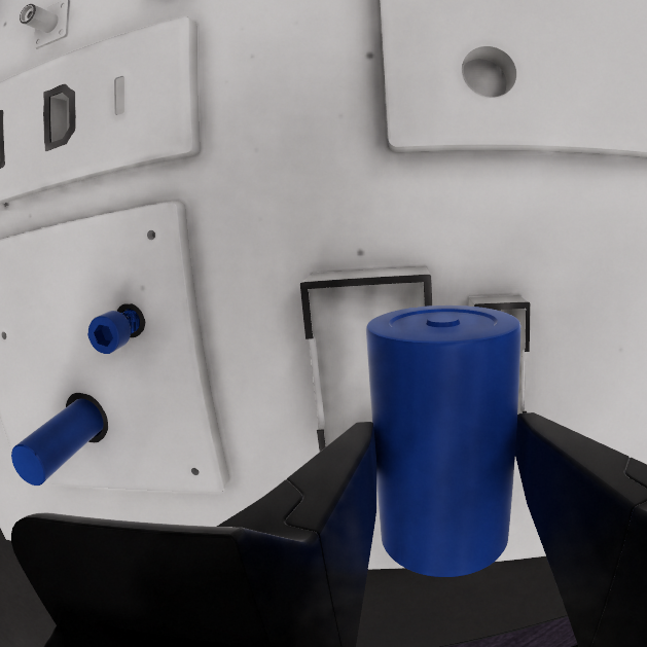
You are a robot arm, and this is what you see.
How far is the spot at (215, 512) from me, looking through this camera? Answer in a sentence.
The z-distance from the camera to the spot at (215, 512) is 7.7 inches.
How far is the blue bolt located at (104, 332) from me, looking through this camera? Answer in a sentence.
The z-distance from the camera to the blue bolt located at (104, 332) is 6.2 inches.
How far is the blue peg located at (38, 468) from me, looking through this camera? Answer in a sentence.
The z-distance from the camera to the blue peg located at (38, 468) is 5.6 inches.
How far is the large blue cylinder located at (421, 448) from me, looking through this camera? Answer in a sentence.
The z-distance from the camera to the large blue cylinder located at (421, 448) is 3.7 inches.
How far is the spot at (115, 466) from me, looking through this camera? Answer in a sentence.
The z-distance from the camera to the spot at (115, 466) is 7.3 inches.
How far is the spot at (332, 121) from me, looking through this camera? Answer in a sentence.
The z-distance from the camera to the spot at (332, 121) is 6.0 inches.
